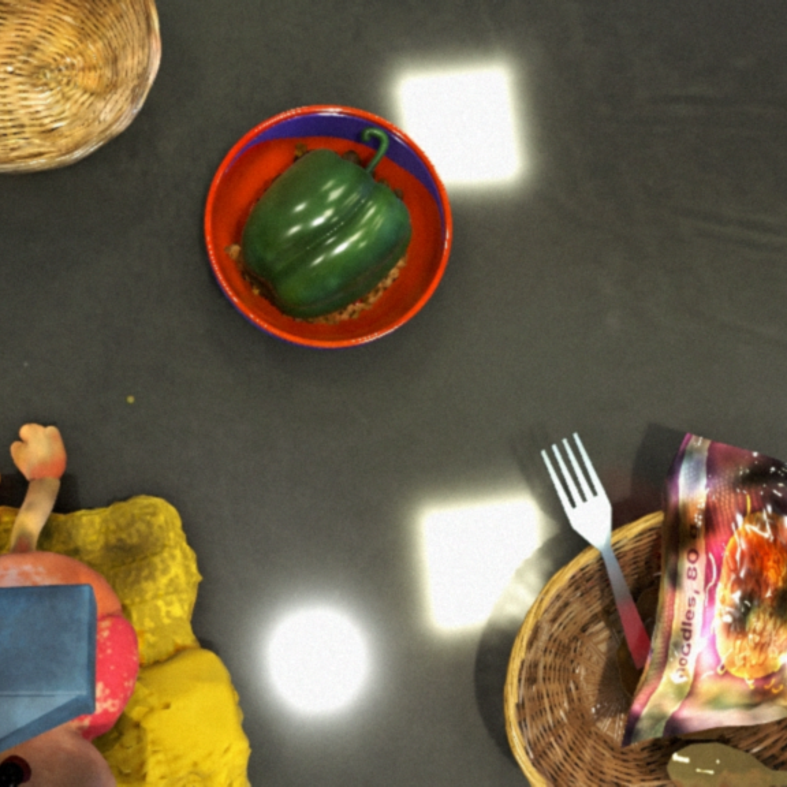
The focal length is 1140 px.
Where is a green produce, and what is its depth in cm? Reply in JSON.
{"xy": [287, 242], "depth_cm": 59.7}
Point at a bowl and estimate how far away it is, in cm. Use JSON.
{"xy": [228, 212], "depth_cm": 66.3}
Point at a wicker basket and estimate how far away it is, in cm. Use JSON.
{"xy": [68, 74], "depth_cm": 68.0}
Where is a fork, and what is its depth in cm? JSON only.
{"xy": [595, 521], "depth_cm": 60.5}
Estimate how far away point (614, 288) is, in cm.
69.0
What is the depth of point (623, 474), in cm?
67.6
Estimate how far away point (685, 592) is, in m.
0.595
